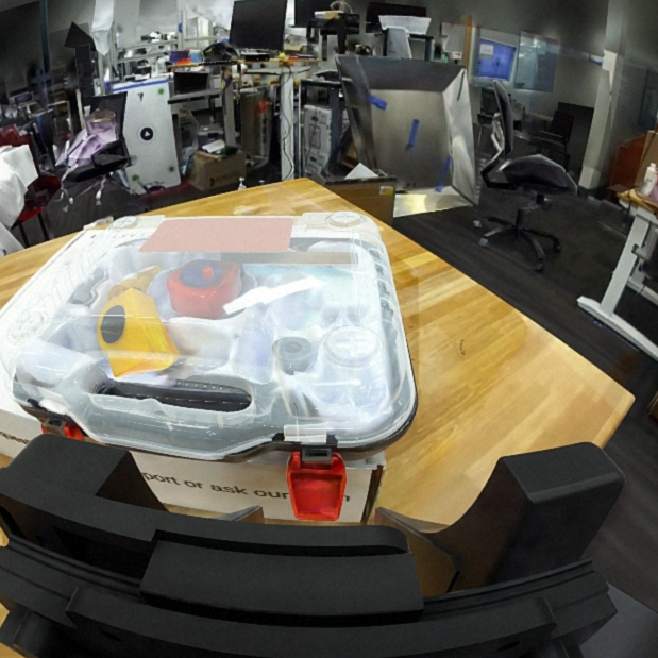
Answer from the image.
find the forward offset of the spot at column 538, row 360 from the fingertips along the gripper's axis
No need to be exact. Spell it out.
twenty-nine centimetres
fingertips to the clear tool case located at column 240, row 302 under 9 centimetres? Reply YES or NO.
NO
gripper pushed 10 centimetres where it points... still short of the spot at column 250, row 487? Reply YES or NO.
NO
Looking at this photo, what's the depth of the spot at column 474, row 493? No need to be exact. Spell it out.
thirty centimetres
